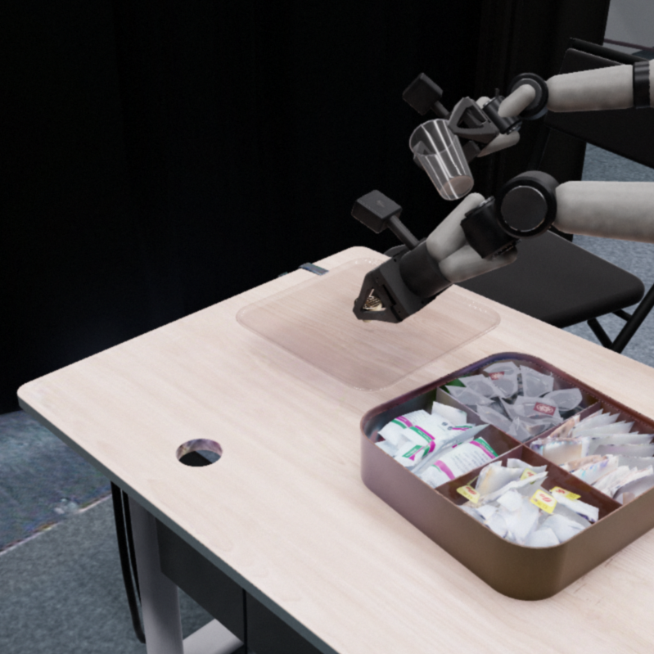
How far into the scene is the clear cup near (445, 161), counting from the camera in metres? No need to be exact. Approximately 1.2 m
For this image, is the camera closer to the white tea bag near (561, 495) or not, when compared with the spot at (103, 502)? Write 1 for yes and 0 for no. 1
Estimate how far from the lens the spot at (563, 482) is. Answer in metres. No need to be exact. Approximately 0.9 m
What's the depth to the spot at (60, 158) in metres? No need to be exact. Approximately 1.9 m
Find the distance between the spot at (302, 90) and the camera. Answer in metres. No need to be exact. Approximately 2.4 m
